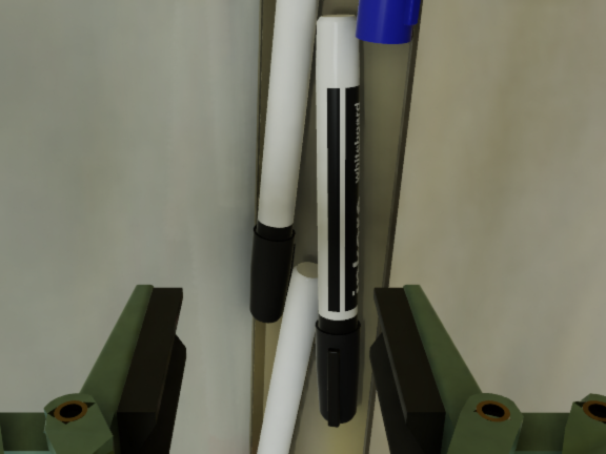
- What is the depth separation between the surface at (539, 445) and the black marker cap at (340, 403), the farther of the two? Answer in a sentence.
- The distance from the camera to the black marker cap at (340, 403) exceeds that to the surface at (539, 445) by 117 mm.
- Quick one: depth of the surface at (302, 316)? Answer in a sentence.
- The depth at the surface at (302, 316) is 254 mm.
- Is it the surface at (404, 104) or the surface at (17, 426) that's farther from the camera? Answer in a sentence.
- Checking the surface at (404, 104) against the surface at (17, 426), the farther from the camera turns out to be the surface at (404, 104).
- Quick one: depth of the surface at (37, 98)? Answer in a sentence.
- Relative to the camera, the surface at (37, 98) sits at a depth of 185 mm.
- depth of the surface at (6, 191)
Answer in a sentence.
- Along the camera's viewing axis, the surface at (6, 191) is 187 mm out.
